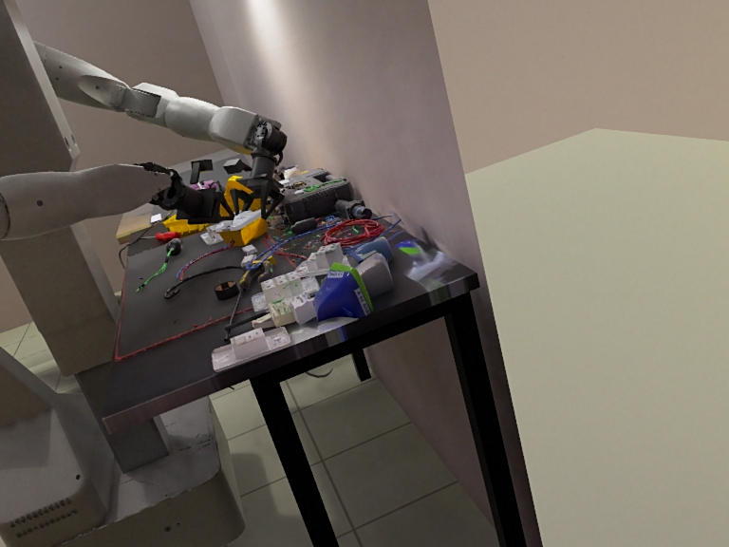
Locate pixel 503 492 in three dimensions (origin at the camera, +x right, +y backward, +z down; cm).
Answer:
(25.5, -115.5, 40.0)

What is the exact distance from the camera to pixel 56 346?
1460 millimetres

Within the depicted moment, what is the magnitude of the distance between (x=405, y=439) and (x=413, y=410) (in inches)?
3.50

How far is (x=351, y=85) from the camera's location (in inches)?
50.50

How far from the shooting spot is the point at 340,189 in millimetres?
1519

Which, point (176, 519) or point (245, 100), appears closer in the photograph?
point (176, 519)

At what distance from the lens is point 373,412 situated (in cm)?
201.8

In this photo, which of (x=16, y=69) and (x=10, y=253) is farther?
(x=10, y=253)

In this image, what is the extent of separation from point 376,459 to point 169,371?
0.987m

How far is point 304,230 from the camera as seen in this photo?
1.446 meters

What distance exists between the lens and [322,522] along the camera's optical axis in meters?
1.049

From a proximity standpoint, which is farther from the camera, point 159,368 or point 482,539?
point 482,539

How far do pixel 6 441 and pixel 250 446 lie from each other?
28.99 inches

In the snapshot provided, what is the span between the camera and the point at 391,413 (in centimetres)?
198.7

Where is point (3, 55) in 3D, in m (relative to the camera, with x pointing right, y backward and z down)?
(-0.724, -1.264, -0.437)

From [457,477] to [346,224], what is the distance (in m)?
0.726

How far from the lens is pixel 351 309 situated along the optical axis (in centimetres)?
94.6
